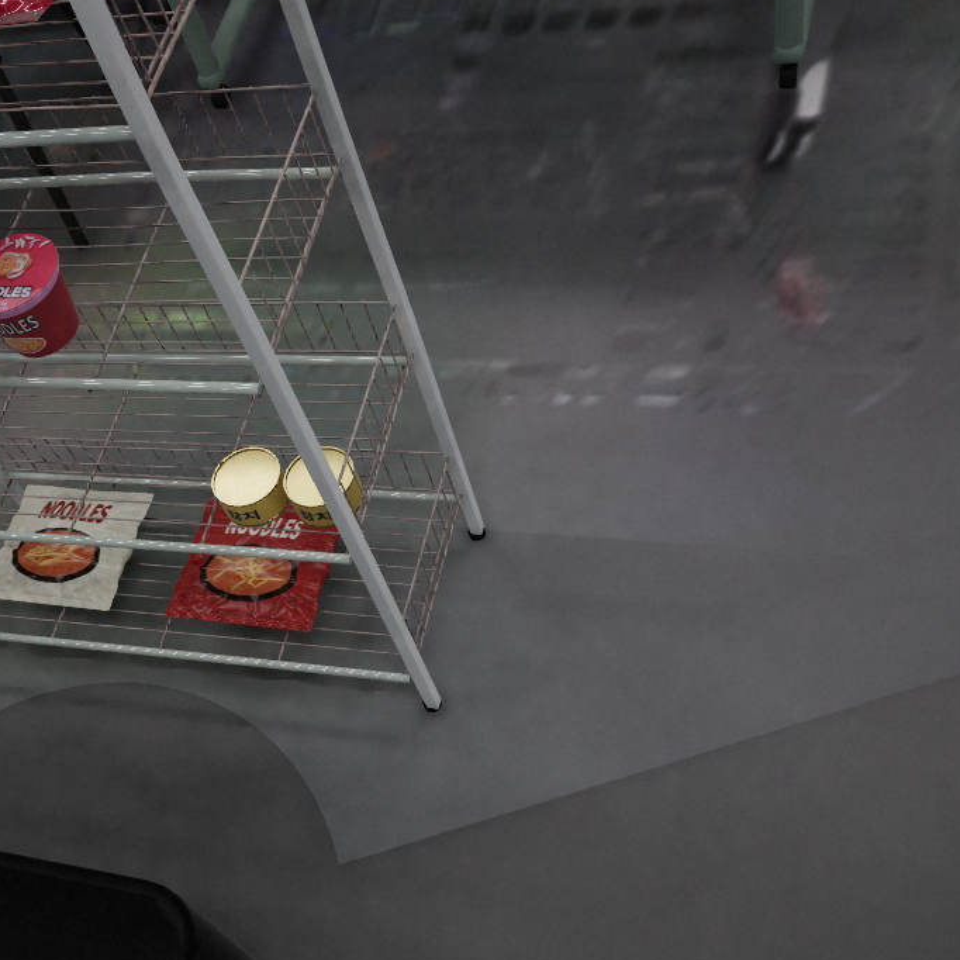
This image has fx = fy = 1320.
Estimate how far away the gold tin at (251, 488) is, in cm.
140.2
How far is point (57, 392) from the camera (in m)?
2.024
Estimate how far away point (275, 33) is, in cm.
233.3
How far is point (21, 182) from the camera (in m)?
1.317
